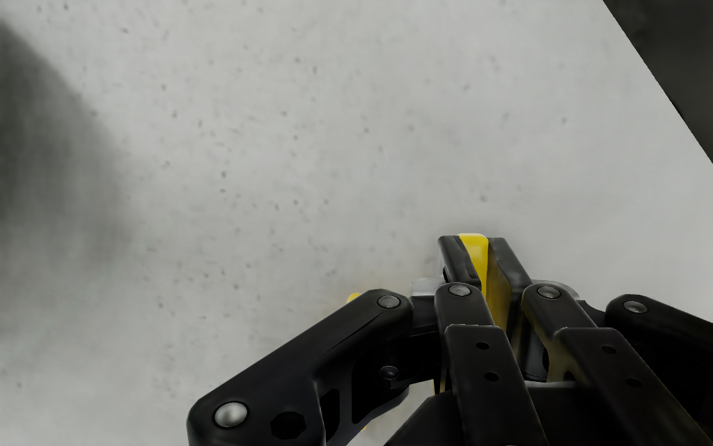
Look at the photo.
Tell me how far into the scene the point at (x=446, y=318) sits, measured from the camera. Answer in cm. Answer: 11.1
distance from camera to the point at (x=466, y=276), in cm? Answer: 13.6
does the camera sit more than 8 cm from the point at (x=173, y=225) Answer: yes
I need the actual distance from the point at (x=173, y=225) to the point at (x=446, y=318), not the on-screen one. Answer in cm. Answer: 12.0
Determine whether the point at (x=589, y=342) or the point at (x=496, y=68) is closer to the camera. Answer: point at (x=589, y=342)
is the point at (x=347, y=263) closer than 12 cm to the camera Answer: no
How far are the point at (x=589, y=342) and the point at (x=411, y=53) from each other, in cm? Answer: 11.2
